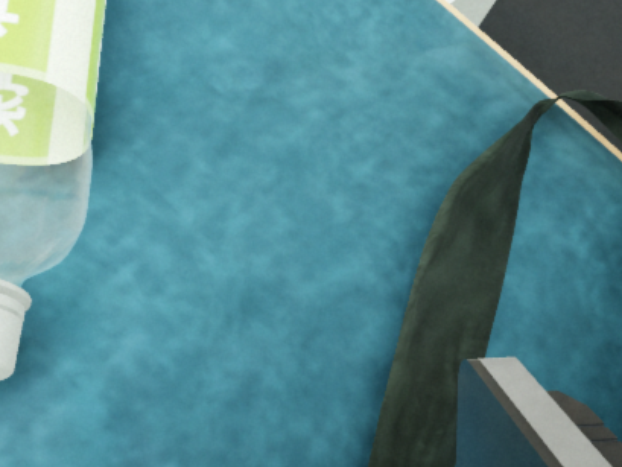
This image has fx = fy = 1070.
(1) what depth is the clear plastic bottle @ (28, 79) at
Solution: That's 0.253m.
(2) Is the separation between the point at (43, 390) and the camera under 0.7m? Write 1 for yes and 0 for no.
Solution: 1
